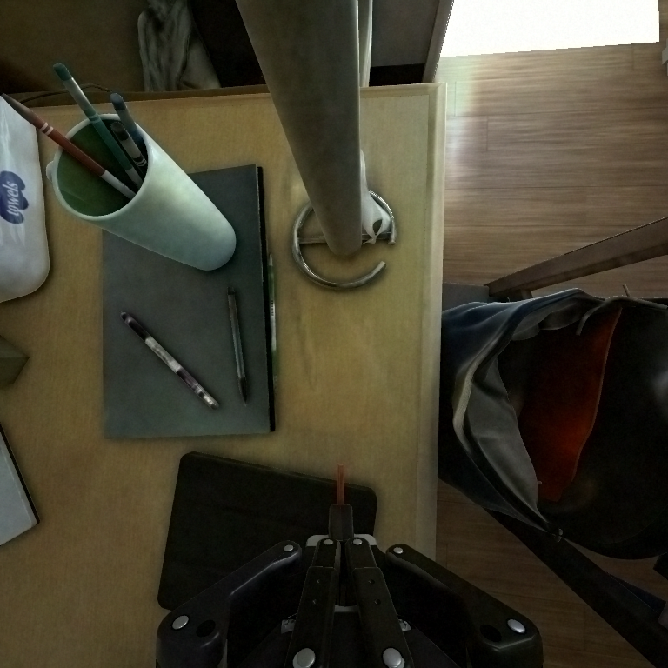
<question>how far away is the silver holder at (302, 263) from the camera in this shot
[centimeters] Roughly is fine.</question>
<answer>35 centimetres.</answer>
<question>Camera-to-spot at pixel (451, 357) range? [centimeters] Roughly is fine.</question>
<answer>39 centimetres.</answer>
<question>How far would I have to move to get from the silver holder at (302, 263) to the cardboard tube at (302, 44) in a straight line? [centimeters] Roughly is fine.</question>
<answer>25 centimetres.</answer>
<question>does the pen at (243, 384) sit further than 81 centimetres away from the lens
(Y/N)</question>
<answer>N.</answer>
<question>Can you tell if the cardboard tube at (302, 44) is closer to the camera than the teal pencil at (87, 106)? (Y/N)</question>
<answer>Y.</answer>
